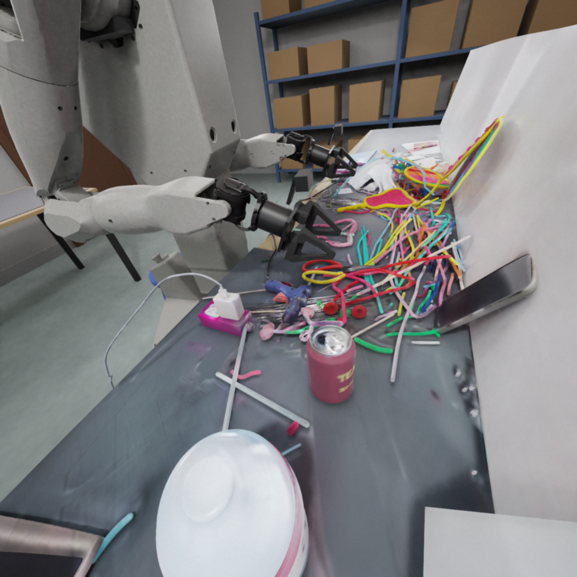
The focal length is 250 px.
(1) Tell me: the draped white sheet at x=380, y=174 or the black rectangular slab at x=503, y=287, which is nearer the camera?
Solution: the black rectangular slab
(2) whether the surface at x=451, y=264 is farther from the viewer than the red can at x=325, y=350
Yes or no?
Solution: yes
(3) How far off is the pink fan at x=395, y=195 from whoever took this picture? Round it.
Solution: 90 cm
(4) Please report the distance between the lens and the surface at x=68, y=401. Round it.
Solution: 130 cm
